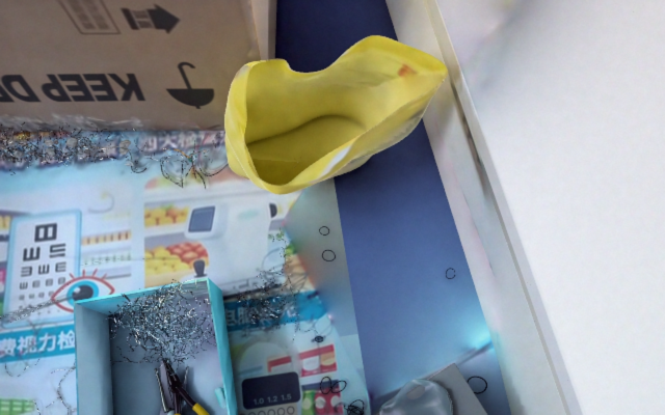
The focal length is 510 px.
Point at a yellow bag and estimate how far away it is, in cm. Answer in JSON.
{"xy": [344, 118], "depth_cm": 80.9}
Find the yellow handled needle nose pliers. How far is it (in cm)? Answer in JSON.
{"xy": [178, 385], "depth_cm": 65.1}
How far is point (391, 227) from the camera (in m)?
0.749
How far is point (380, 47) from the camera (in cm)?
59.4
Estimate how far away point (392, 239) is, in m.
0.743
